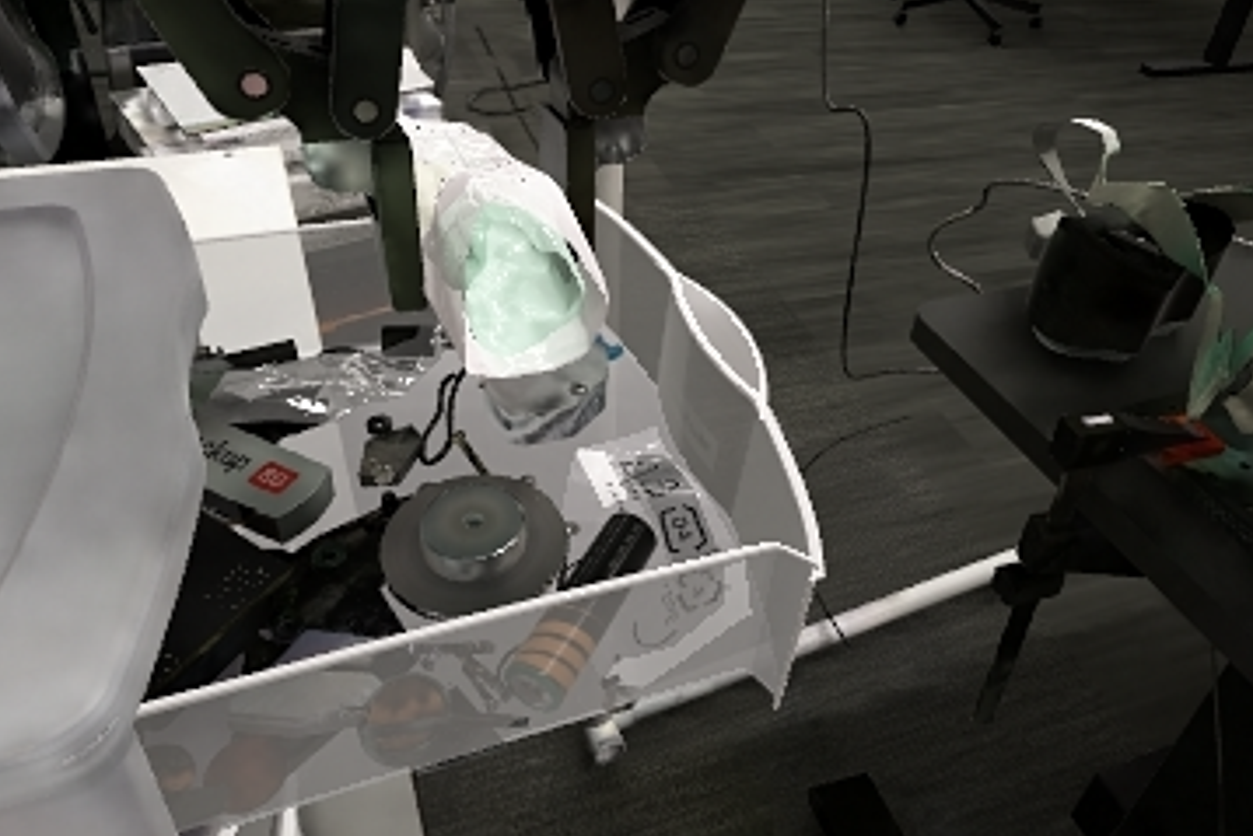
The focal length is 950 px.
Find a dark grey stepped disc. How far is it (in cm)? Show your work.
Location: (467, 571)
Edges: (381, 566), (562, 521)
Size in pixels = sqrt((562 - 381)**2 + (566 - 521)**2) = 187 px
Real size ~ 4.3 cm
Distance = focal length * real size / size in pixels = 950 * 4.3 / 187 = 21.8 cm
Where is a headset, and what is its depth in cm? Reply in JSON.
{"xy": [1139, 295], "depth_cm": 57.7}
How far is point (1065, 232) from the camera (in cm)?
57.7
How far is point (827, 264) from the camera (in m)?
2.141
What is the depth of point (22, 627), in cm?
14.1
